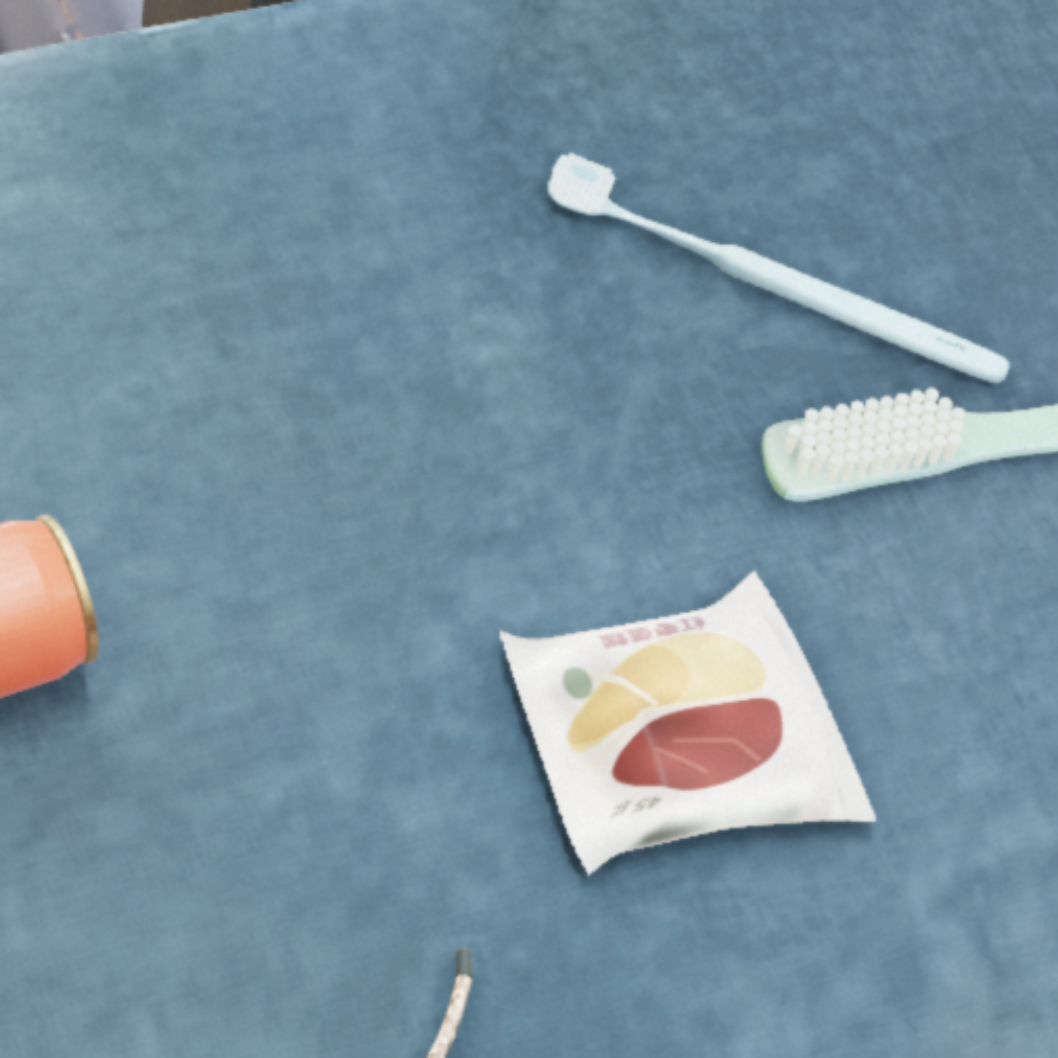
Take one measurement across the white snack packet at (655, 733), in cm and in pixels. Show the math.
Physical span ≈ 10.2 cm
Edges: (543, 761), (821, 694)
Apparent span = √((821 - 543)² + (761 - 694)²) = 286 px
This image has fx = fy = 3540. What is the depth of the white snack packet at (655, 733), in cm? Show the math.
Distance = focal length · physical span / apparent span = 3540 · 10.2 / 286 = 126.3 cm
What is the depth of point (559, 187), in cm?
133.5
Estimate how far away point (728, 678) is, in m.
1.205
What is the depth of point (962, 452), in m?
1.286
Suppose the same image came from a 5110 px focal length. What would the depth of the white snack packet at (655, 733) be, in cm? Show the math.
Distance = focal length · physical span / apparent span = 5110 · 10.2 / 286 = 182.2 cm
